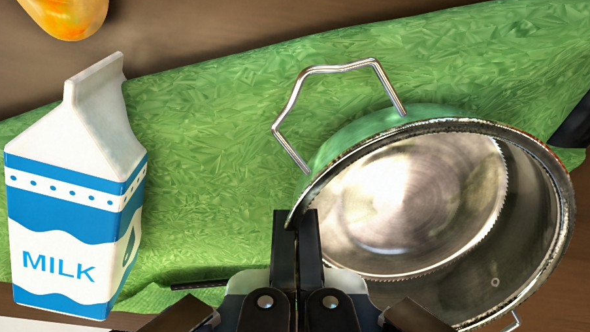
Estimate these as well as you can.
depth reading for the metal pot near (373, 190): 14.8 cm
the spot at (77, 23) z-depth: 12.0 cm
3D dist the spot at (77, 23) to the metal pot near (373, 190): 11.9 cm
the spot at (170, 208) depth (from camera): 16.4 cm
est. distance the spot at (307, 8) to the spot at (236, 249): 11.8 cm
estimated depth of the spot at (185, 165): 14.8 cm
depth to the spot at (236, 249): 18.9 cm
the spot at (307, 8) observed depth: 13.8 cm
